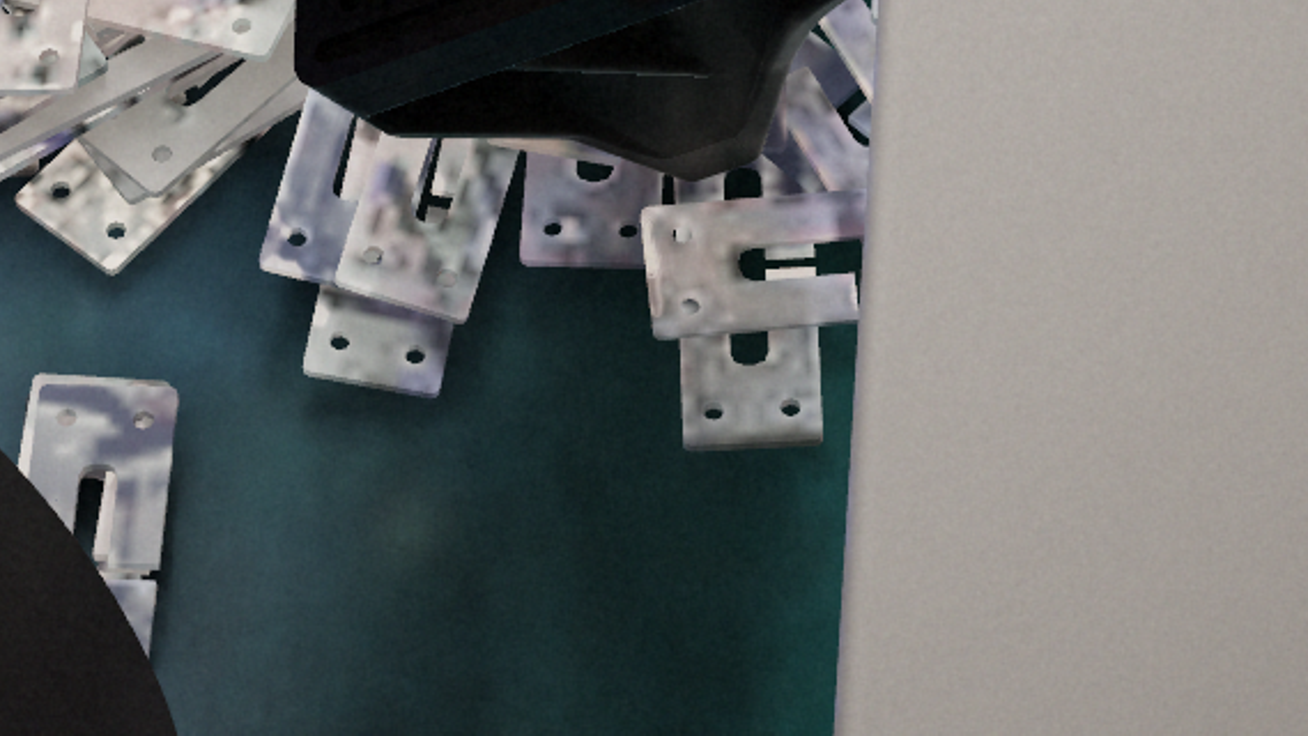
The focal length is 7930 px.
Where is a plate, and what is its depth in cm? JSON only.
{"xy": [378, 355], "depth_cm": 105.3}
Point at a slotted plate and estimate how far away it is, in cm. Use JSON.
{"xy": [378, 226], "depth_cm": 105.8}
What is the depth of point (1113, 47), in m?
0.502
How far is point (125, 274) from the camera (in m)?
1.066
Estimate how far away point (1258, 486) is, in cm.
48.2
